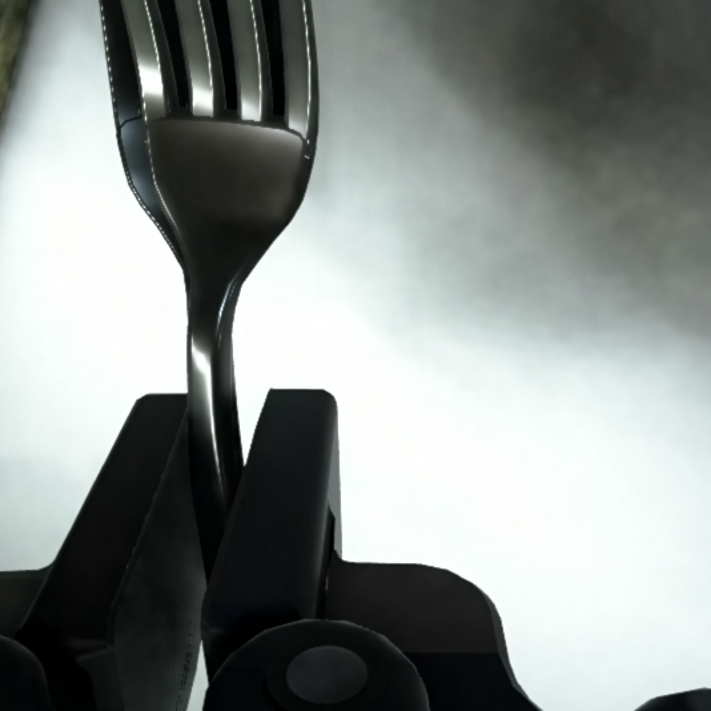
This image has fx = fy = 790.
How far does the camera sit from the fork near (256, 189), in inches?
3 in
Verify: the spot at pixel (97, 123) has smaller depth from the camera than the spot at pixel (249, 84). Write 1 for yes and 0 for no.
0
Is the spot at pixel (413, 140) at less than 2.2 in from the camera? Write 1 for yes and 0 for no.
0
What distance separates the spot at pixel (413, 140) from the fork near (256, 189), in inches?
2 in
Distance from the spot at pixel (448, 168) to the spot at pixel (172, 224), in inches?
2 in
How much distance separates the camera from the spot at pixel (553, 205), in inches?
4 in
